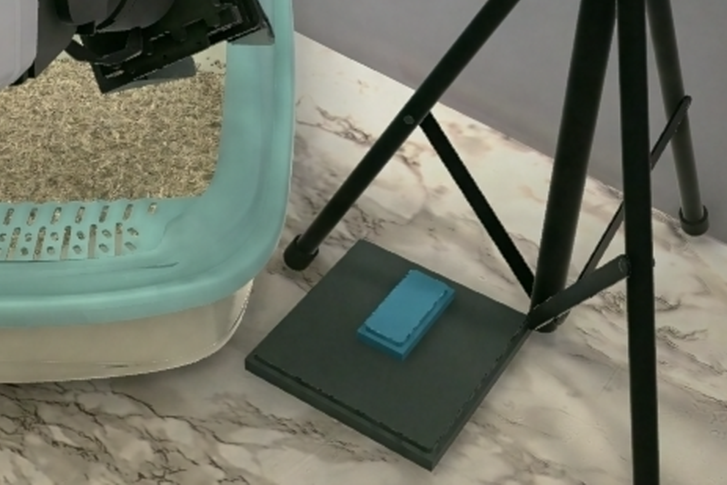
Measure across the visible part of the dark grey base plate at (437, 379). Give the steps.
Real size ≈ 12.8 cm
Opposite edges: (303, 296), (484, 396)
Size in the image = √((484 - 303)² + (396 - 296)²) = 207 px
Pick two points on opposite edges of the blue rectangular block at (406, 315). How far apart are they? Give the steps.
Real size ≈ 3.2 cm
Opposite edges: (386, 298), (426, 331)
Size in the image = √((426 - 386)² + (331 - 298)²) = 52 px
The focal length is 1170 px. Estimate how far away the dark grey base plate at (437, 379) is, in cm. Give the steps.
Distance from the camera = focal length × real size / size in the image = 1170 × 12.8 / 207 = 72.3 cm
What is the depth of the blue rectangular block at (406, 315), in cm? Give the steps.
Distance from the camera = focal length × real size / size in the image = 1170 × 3.2 / 52 = 72.0 cm
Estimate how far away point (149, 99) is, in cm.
88.6
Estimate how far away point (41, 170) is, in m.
0.824
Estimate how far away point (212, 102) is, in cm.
90.4
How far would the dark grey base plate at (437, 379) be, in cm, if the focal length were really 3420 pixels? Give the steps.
Distance from the camera = focal length × real size / size in the image = 3420 × 12.8 / 207 = 211.5 cm
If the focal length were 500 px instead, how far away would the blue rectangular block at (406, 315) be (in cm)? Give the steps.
Distance from the camera = focal length × real size / size in the image = 500 × 3.2 / 52 = 30.8 cm
